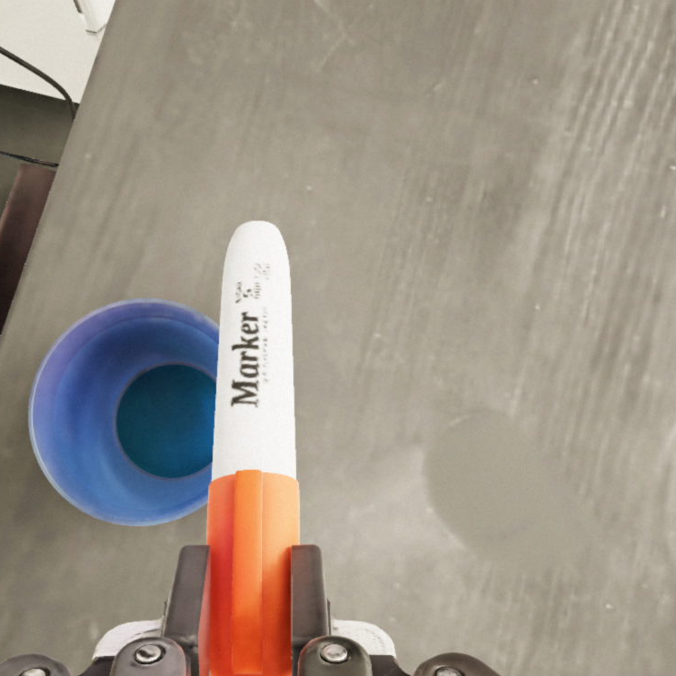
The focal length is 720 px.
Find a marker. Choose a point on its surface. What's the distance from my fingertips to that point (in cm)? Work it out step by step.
Where the fingertips would meet: pixel (252, 581), depth ~ 16.9 cm
Marker: pixel (247, 365), depth ~ 19.2 cm
Ahead = object depth - fingertip depth = 19.2 - 16.9 = 2.3 cm
Right of the fingertips ~ -0.2 cm
Down from the fingertips ~ -5.0 cm
Total distance = sqrt(ahead**2 + right**2 + down**2) = sqrt(2.3**2 + (-0.2)**2 + (-5.0)**2) = 5.5 cm
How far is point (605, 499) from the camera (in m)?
0.316
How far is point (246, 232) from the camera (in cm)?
22.0
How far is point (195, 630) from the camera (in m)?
0.134
